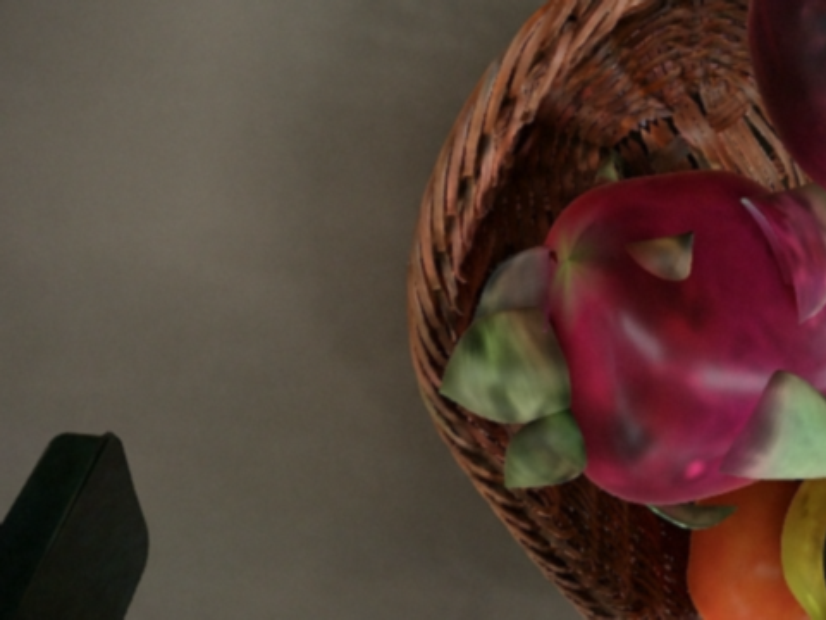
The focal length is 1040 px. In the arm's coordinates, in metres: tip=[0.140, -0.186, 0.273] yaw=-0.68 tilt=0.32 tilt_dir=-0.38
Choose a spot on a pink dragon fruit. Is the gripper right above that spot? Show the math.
Pink dragon fruit: pixel (616, 347)
Spot straight below the gripper: (316, 24)
Offset right in the image ≈ 0.058 m
Offset up in the image ≈ -0.061 m
Image right, in the arm's axes = (cos(yaw), sin(yaw)) = (cos(-0.68), sin(-0.68)) = (0.778, -0.629)
Image up, in the arm's axes = (-sin(yaw), cos(yaw)) = (0.629, 0.778)
Move = offset right × image right + offset up × image up = 0.058 × (0.778, -0.629) + (-0.061) × (0.629, 0.778) = (0.007, -0.084) m
New position = tip + move = (0.140, -0.186) + (0.007, -0.084) = (0.147, -0.270) m
Length of the move = √(0.007² + (-0.084)²) = 0.084 m
Lined up (within 0.02 m)? 0.084 ≥ 0.02, so no
